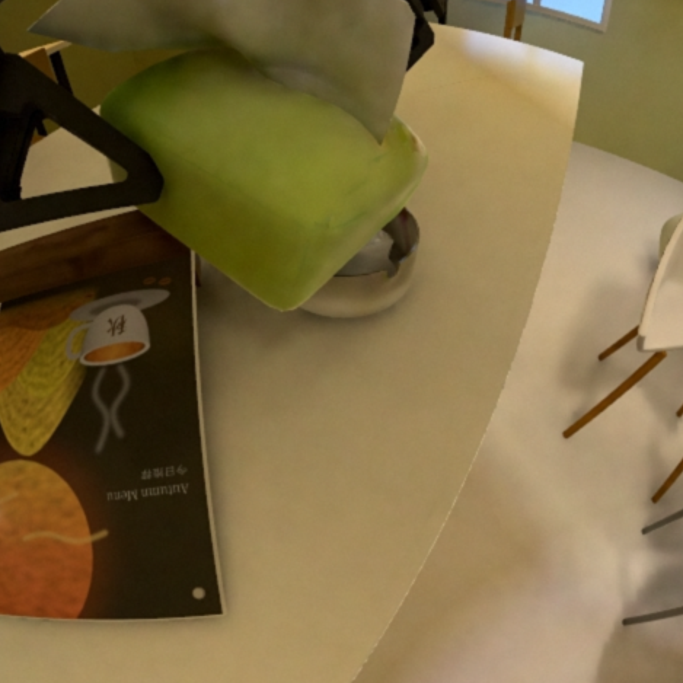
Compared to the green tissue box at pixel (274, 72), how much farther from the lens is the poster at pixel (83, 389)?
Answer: Roughly 3.8 centimetres.
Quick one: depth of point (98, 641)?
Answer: Estimated at 12.0 centimetres.
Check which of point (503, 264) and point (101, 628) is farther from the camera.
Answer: I think point (503, 264).
